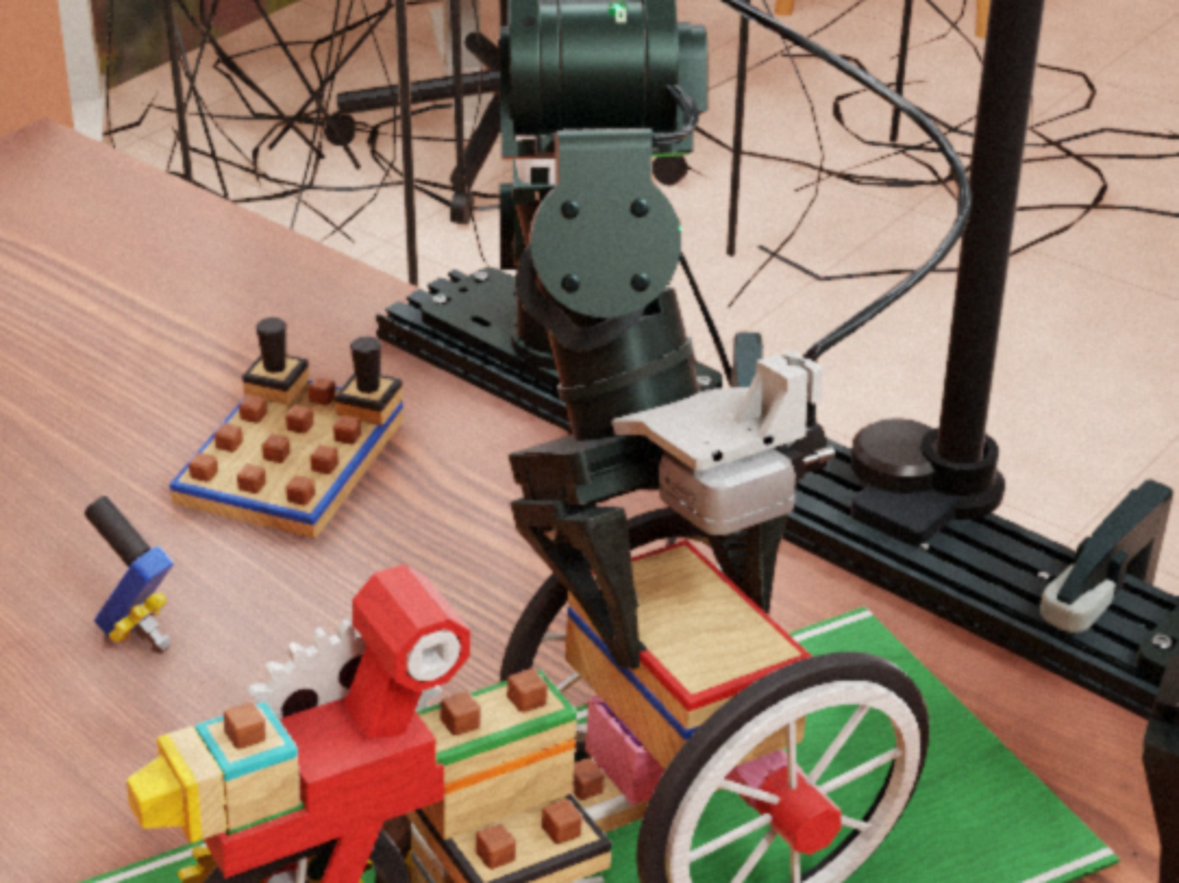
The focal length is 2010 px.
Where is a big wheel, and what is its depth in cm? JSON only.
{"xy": [777, 805], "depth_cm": 85.3}
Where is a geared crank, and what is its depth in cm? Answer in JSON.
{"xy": [149, 570], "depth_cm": 104.3}
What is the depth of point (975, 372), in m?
1.065
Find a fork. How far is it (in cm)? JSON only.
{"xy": [370, 731], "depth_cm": 80.0}
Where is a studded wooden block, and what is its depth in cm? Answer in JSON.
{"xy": [497, 857], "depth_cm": 83.1}
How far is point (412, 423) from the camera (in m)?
1.246
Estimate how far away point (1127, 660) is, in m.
1.009
